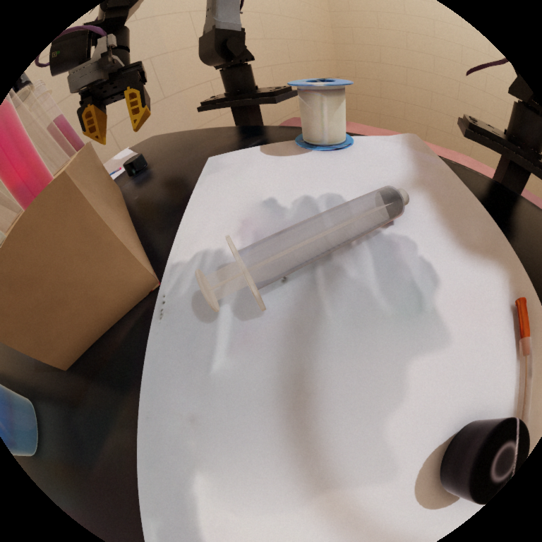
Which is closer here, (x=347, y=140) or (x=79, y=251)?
(x=79, y=251)

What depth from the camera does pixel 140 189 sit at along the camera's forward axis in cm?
18.9

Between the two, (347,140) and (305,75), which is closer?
(347,140)

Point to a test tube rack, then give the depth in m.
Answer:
(51, 298), 0.064 m

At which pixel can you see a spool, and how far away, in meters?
(330, 130), 0.148 meters

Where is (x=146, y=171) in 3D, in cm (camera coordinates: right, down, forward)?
(-15.2, -12.1, 21.9)

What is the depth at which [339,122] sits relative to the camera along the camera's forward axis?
144 millimetres

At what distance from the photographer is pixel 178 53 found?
47.5 centimetres

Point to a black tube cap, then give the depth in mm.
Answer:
(133,169), 220 mm

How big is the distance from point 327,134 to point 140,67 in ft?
0.868

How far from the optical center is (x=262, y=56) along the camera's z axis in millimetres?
774

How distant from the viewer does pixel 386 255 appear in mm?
92

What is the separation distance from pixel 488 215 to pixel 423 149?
9.0 centimetres

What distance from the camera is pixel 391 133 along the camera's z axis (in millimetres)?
773

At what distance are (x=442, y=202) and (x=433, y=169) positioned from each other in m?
0.045

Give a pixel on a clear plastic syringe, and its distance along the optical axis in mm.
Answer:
(257, 262), 80 mm

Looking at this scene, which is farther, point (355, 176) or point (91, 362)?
point (355, 176)

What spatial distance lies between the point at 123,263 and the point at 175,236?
1.82 inches

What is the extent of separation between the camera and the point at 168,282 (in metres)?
0.105

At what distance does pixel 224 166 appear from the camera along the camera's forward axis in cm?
17.0

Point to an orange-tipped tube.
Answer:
(516, 302)

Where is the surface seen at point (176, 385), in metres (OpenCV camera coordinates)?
(-0.038, 0.046, 0.074)
